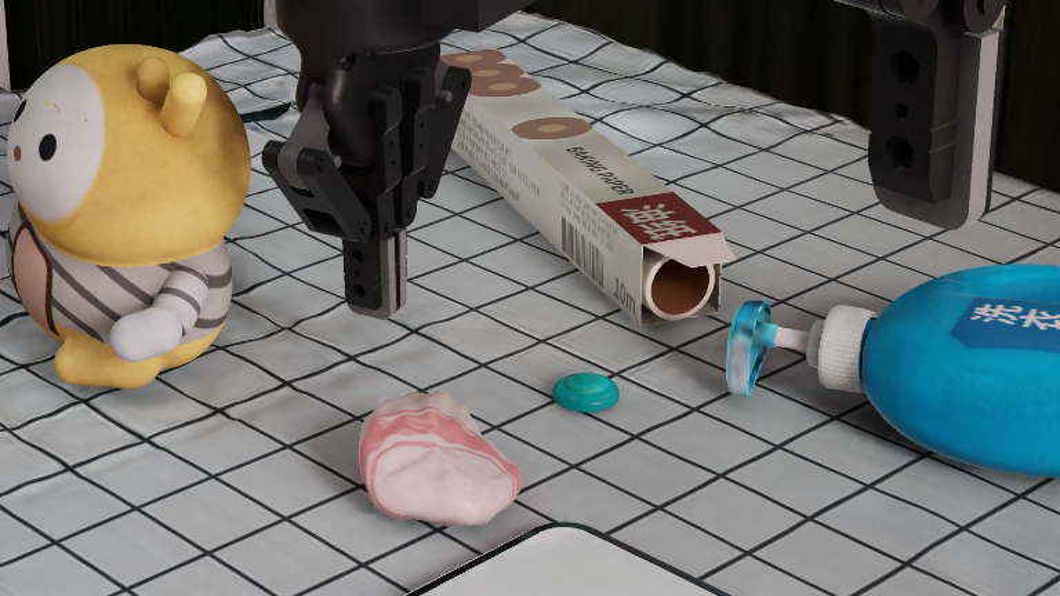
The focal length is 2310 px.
The real-world width of the small teal disc located at (x=594, y=388) is close to 30mm.
The long baking paper box located at (x=610, y=222) lies at roughly 1096mm from the camera.
The long baking paper box located at (x=610, y=222) lies at a distance from the yellow plush toy located at (x=105, y=229) of about 254mm.
